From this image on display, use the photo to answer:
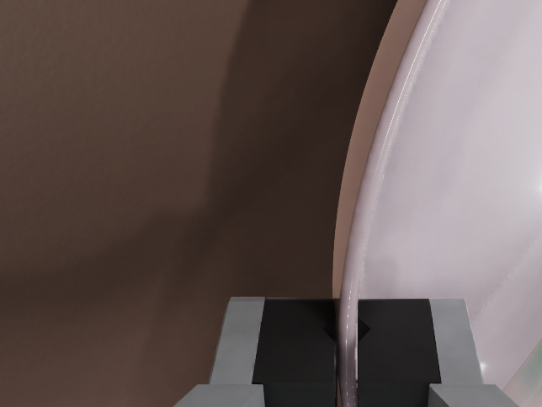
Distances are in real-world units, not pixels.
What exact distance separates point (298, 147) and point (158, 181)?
0.03 meters

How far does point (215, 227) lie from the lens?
6.04 inches

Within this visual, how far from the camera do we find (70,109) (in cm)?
12.8

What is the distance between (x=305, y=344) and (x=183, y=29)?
0.224ft

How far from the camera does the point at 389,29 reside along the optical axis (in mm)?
82

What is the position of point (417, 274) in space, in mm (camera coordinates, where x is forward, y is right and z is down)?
(116, 25, 12)

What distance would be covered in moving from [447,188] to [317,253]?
0.06 m

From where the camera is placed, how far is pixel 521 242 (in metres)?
0.12

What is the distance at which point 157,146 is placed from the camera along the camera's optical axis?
0.455 ft

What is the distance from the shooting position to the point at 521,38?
0.10m

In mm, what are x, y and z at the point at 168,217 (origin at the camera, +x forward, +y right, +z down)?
(148, -21, 3)

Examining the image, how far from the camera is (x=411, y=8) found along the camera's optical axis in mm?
75

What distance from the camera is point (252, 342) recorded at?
0.09 meters

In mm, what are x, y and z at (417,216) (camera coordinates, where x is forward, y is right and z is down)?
(109, 23, 2)

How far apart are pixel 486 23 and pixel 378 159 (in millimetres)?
35

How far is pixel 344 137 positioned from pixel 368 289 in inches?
2.08

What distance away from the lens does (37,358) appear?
0.496 ft

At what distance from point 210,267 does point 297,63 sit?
0.162 feet
